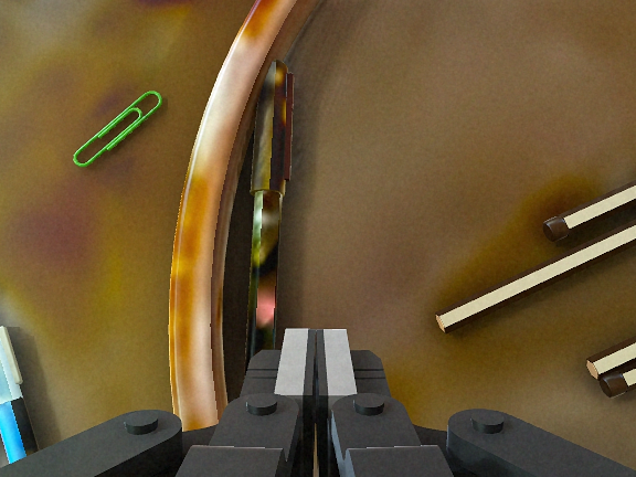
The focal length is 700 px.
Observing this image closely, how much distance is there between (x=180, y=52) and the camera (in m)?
0.276

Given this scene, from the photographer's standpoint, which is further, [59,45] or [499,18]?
[59,45]

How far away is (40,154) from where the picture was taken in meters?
0.266

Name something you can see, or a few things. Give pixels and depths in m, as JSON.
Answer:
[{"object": "blue pen", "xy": [21, 428], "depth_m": 0.233}, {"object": "striped pencil", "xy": [507, 296], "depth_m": 0.222}, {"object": "green paper clip", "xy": [140, 120], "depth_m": 0.266}, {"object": "dark pen", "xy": [274, 98], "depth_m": 0.236}]

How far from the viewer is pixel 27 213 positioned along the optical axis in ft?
0.855

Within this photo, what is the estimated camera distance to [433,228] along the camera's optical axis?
0.236 metres

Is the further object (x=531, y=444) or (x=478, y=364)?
(x=478, y=364)

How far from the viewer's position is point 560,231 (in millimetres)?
227

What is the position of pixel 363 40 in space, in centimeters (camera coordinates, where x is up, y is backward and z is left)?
(7.2, -25.4, -1.7)

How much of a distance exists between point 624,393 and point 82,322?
0.186m

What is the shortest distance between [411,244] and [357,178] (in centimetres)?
3.0

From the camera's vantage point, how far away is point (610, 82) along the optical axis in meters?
0.248

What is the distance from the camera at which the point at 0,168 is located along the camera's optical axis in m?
0.265

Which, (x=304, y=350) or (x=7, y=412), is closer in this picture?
(x=304, y=350)

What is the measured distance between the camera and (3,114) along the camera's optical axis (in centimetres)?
27.1

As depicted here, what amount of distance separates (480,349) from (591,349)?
0.036m

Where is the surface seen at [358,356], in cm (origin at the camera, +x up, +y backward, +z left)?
(-2.5, -14.8, -0.9)

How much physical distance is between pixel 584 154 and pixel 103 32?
190 mm
